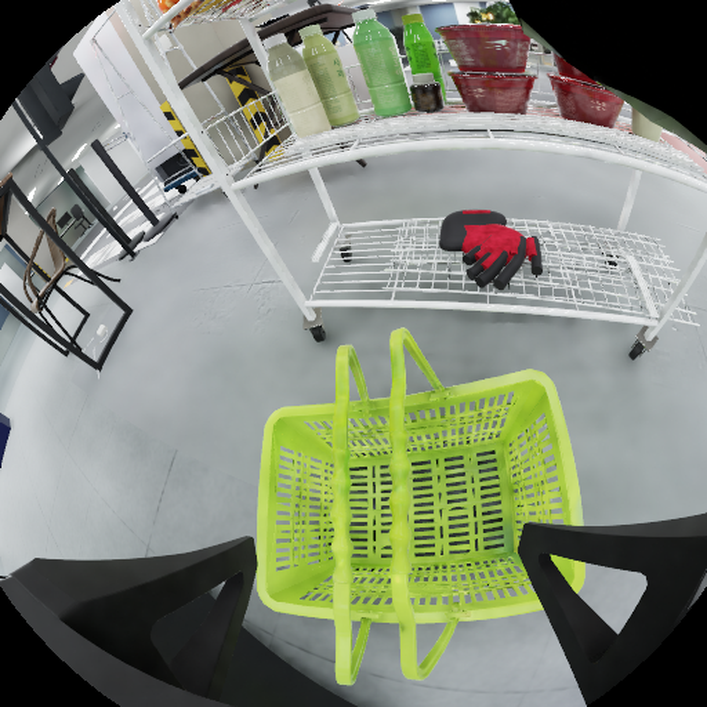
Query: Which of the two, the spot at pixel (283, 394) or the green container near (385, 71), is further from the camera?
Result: That would be the spot at pixel (283, 394).
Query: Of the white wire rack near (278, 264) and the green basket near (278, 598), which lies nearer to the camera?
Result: The green basket is closer.
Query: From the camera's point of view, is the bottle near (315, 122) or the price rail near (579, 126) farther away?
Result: The bottle sits farther back.
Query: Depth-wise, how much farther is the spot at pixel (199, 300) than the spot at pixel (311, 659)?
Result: The spot at pixel (199, 300) sits 598 mm further back.
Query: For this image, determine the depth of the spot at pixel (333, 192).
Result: 1008 mm or so.
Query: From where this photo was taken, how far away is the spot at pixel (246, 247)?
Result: Somewhere near 974 mm.
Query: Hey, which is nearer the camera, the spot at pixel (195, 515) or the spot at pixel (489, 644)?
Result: The spot at pixel (489, 644) is nearer.
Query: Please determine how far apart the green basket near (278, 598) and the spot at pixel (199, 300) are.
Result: I get 914 mm.
